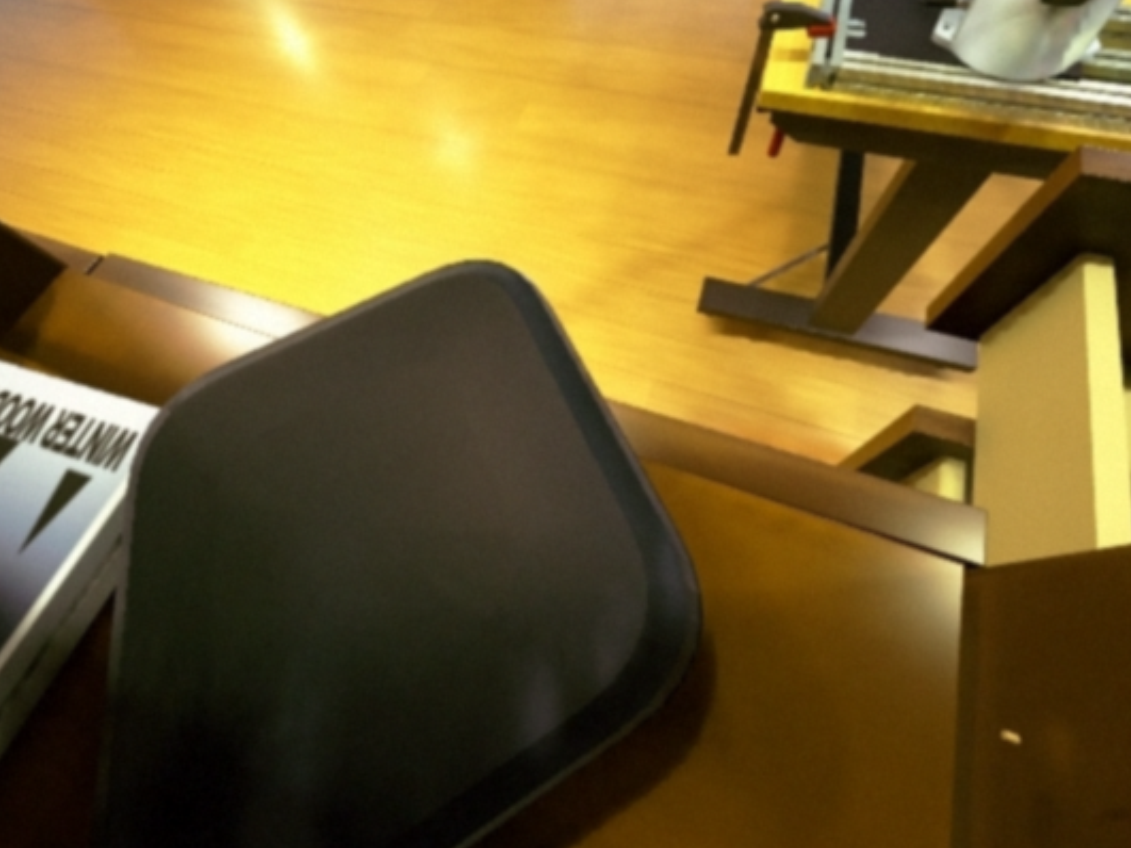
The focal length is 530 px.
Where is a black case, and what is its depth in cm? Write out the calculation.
Position in the image: (373, 657)
Endpoints: (102, 729), (638, 461)
Size in the image = sqrt((638 - 102)**2 + (729 - 461)**2) = 599 px
True size ~ 11.6 cm
Distance = focal length * true size / size in the image = 530 * 11.6 / 599 = 10.3 cm
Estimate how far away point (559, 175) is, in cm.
170.2
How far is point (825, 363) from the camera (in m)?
1.32
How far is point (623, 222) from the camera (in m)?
1.59
